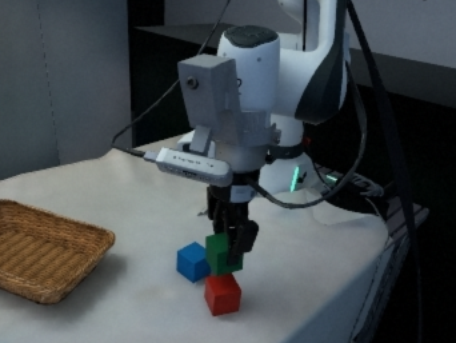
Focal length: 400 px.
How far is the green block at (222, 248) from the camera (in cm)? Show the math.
Physical span ≈ 6.9 cm
Opposite edges: (218, 233), (229, 273)
Span in the image = sqrt((229 - 218)^2 + (273 - 233)^2) = 41 px
Depth = focal length * physical span / span in the image = 400 * 6.9 / 41 = 67.3 cm
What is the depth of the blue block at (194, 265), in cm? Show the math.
Physical span ≈ 6.7 cm
Opposite edges: (184, 247), (201, 278)
Span in the image = sqrt((201 - 184)^2 + (278 - 247)^2) = 35 px
Depth = focal length * physical span / span in the image = 400 * 6.7 / 35 = 76.6 cm
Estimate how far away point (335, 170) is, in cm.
128.0
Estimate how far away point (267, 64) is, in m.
0.49
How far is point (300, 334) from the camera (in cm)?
70.2
